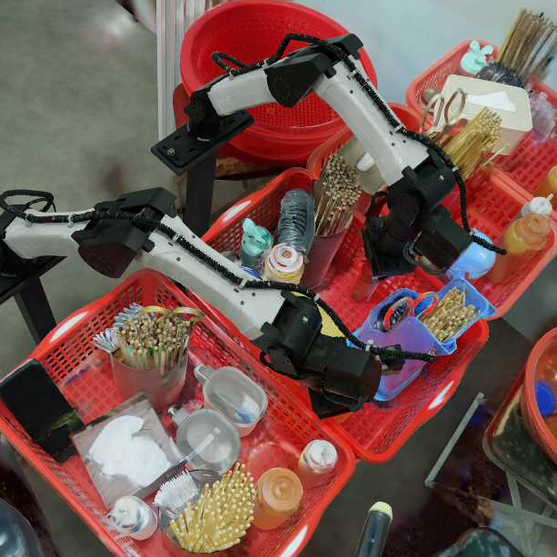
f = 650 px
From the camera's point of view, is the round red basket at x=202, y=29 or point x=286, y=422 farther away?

Farther: the round red basket at x=202, y=29

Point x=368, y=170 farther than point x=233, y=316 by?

Around 0.46 m, I think.

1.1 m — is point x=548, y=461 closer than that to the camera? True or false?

false

